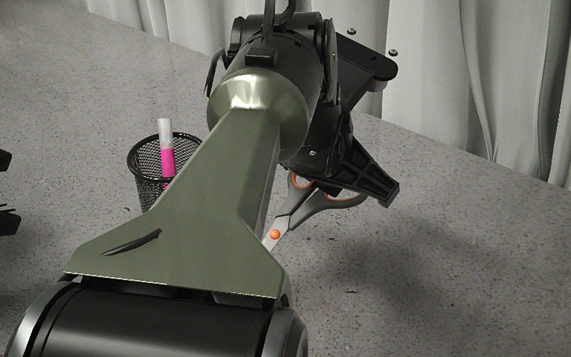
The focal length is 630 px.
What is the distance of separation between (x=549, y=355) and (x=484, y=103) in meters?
0.34

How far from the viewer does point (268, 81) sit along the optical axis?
0.33m

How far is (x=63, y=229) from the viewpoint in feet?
2.43

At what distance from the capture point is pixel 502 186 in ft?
2.59

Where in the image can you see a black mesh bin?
(136,170)

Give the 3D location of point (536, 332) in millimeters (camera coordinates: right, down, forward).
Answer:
(243, 149, 613)

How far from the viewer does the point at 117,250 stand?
0.23 meters

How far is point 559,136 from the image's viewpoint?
767mm

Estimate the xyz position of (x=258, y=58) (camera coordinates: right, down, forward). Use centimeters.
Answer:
(-1.4, -6.4, 33.6)

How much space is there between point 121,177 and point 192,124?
14.4 centimetres

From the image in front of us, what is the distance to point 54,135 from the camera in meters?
0.90

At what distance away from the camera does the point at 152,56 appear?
1.08 m

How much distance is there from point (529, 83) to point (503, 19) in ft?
0.31

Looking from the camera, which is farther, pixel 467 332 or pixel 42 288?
pixel 42 288

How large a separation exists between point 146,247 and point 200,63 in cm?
85.5

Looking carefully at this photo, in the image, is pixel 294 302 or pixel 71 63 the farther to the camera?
pixel 71 63

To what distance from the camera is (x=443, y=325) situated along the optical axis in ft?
2.04

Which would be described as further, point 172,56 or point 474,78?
point 172,56

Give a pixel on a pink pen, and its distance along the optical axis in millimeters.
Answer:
(166, 155), 708 millimeters
